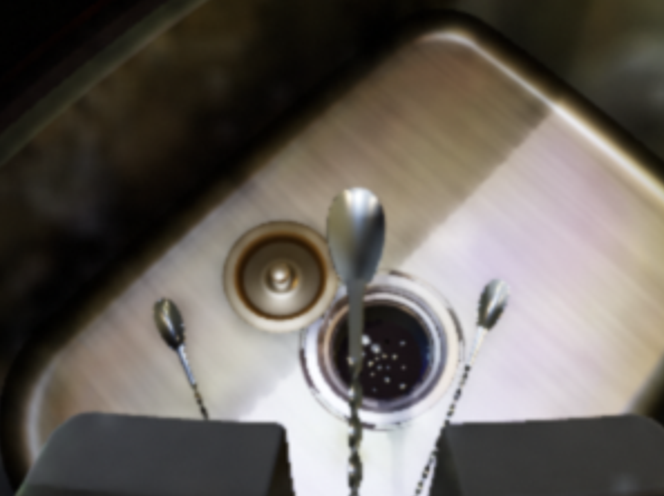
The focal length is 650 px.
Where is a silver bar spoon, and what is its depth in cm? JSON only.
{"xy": [361, 206], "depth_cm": 22.1}
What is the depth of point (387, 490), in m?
0.401
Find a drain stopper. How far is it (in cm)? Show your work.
Pixel: (293, 280)
Edge pixels: (263, 223), (294, 330)
Span in pixels = √((294 - 263)² + (330 - 223)²) = 111 px
Real span ≈ 8.1 cm
Distance from the camera = focal length × real span / span in pixels = 650 × 8.1 / 111 = 47.4 cm
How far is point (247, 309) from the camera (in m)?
0.436
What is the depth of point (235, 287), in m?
0.443
